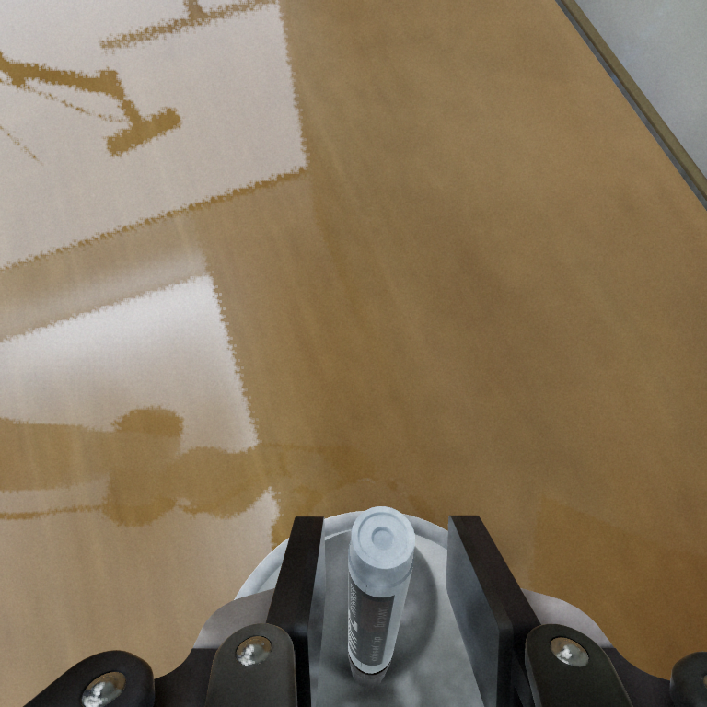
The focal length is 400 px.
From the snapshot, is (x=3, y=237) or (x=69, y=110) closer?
(x=3, y=237)

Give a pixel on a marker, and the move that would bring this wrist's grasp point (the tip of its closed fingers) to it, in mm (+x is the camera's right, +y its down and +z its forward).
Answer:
(379,603), offset (-1, 17, 4)

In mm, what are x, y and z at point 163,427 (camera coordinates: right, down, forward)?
(-105, 41, 222)

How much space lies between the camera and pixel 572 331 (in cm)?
23.4

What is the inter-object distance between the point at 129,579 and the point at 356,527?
0.16 meters

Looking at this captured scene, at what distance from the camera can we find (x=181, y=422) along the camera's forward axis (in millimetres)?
222

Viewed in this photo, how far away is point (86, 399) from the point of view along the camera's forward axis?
226 mm

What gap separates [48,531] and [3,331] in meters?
0.12

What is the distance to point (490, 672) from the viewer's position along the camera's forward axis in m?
0.07

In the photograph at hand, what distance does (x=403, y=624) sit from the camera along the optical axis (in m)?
0.19

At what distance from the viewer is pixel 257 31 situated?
0.976 ft

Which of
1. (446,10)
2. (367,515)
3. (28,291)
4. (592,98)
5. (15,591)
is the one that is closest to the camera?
(367,515)

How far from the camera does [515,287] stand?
9.53 inches

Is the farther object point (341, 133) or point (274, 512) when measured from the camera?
point (341, 133)

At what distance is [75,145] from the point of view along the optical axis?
272mm

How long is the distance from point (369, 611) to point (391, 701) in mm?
85

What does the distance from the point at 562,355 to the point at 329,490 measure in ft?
0.50

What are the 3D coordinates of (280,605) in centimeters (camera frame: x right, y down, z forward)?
(-1.3, 4.6, 7.3)
